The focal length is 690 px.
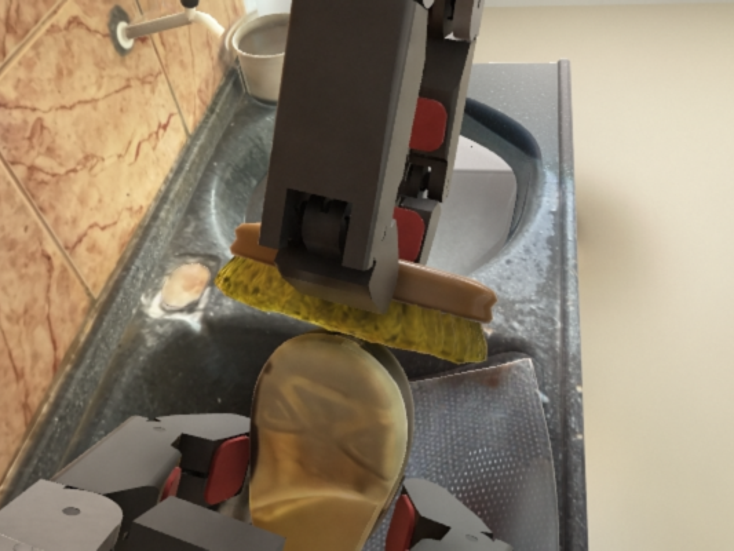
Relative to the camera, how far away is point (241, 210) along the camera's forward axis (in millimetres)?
1088

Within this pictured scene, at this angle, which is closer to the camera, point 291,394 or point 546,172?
point 291,394

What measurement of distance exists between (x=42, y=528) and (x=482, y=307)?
19.6 centimetres

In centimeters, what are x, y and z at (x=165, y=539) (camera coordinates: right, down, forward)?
(-5.7, 7.5, 19.9)

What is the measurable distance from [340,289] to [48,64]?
0.61 m

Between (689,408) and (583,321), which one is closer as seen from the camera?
(689,408)

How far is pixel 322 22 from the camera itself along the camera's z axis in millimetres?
220

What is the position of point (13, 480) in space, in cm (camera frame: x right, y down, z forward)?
(-36.0, 20.8, 71.6)

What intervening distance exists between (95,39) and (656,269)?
1.65 meters

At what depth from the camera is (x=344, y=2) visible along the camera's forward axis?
0.711 feet

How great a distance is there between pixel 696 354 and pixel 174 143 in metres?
1.42

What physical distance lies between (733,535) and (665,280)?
728 millimetres

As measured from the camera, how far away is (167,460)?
308 millimetres

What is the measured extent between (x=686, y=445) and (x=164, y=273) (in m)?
1.29

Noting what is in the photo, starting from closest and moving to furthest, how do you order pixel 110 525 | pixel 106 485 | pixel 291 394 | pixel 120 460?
pixel 110 525 → pixel 106 485 → pixel 120 460 → pixel 291 394

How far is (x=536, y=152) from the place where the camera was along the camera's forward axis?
102.9cm

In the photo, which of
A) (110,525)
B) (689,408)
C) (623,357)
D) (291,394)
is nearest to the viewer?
(110,525)

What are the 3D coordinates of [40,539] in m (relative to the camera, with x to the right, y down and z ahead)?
(-0.105, 0.085, 0.225)

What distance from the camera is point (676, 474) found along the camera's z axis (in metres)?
1.56

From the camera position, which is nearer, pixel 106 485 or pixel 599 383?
pixel 106 485

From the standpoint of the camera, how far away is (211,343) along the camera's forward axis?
89.2 cm

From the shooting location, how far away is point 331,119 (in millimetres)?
227

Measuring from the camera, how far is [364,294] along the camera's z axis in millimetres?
261
